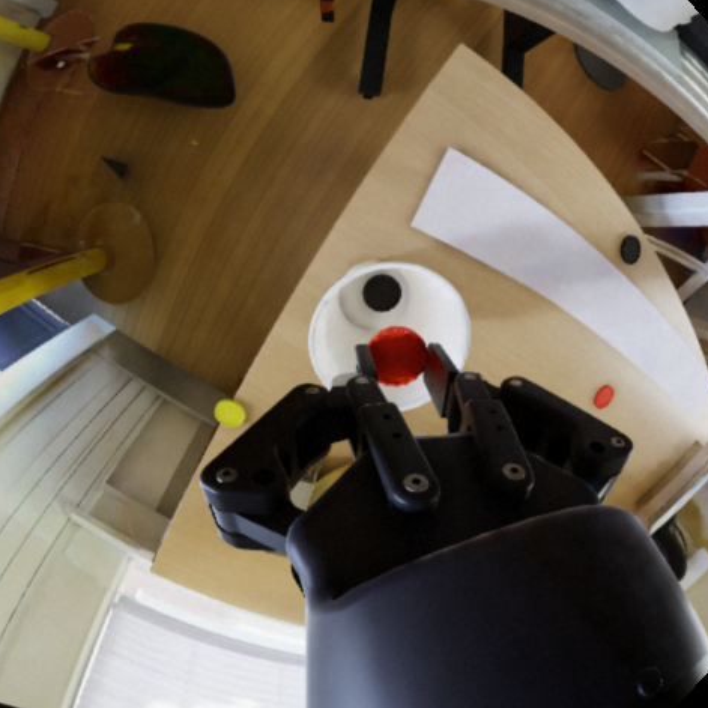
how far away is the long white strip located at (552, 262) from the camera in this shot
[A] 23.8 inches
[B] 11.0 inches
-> B
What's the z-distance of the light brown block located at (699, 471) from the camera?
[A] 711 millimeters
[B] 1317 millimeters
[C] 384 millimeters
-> C
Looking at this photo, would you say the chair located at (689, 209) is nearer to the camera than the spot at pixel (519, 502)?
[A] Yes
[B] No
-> B
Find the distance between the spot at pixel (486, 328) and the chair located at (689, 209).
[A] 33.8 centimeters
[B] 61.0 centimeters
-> A
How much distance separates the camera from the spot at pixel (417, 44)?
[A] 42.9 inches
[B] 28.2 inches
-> B
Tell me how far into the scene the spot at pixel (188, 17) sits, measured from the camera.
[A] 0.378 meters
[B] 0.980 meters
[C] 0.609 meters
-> C
